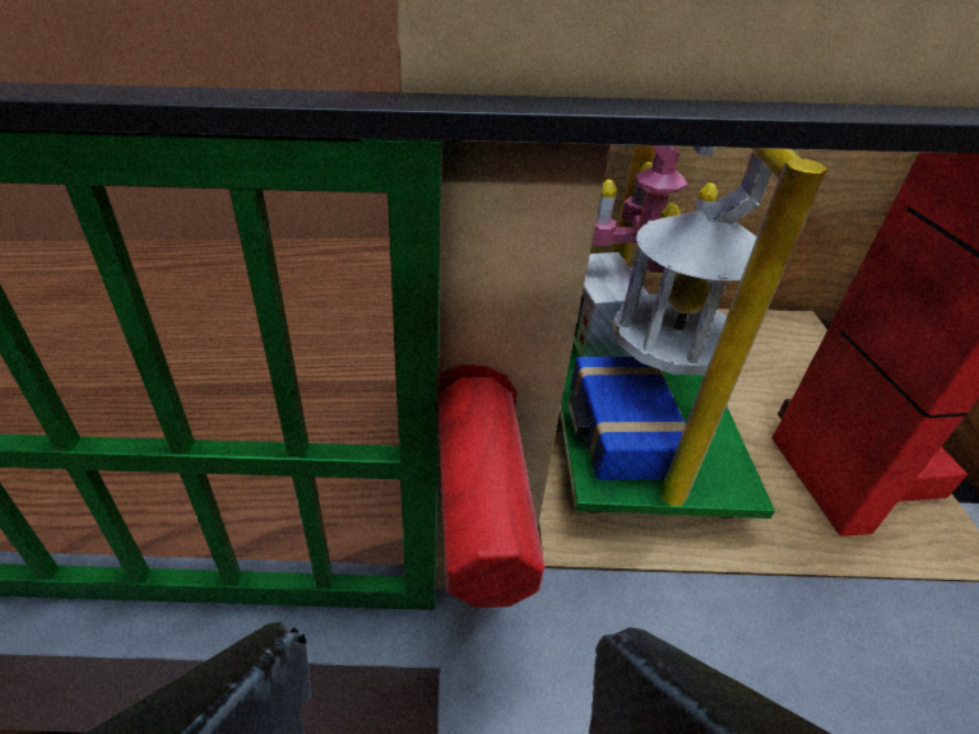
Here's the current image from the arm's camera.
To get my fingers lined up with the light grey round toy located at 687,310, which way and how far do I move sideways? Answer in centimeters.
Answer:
6.7 cm to the right.
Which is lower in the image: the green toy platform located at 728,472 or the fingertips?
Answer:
The fingertips.
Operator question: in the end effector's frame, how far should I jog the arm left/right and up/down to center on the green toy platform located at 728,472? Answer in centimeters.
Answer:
8.7 cm to the right and 2.0 cm down.
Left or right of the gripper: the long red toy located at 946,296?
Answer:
Right.
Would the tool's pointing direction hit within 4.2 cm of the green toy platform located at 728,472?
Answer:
No.
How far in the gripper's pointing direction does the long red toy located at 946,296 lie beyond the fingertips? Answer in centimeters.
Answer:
8.3 cm.
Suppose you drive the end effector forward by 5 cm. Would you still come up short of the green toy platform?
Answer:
Yes.
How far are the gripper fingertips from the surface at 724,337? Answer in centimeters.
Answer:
10.3 cm.
